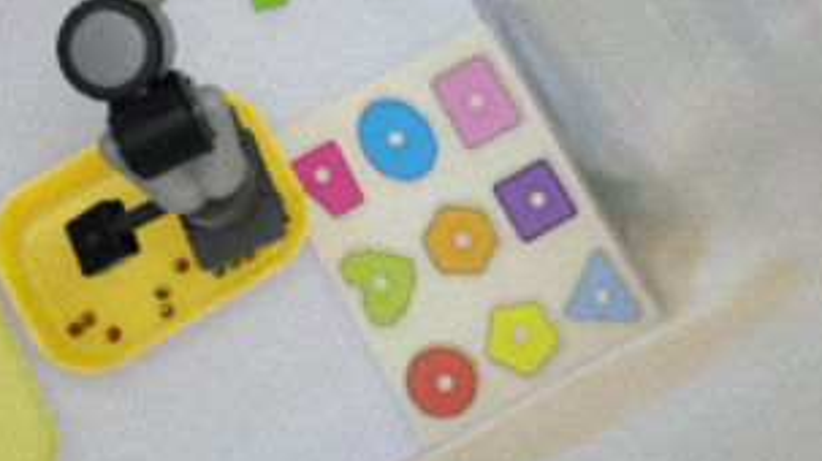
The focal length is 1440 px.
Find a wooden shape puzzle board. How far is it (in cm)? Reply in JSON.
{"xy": [451, 302], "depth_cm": 115.1}
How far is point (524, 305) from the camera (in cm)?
115.0
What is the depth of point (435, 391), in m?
1.134
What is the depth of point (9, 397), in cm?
112.9
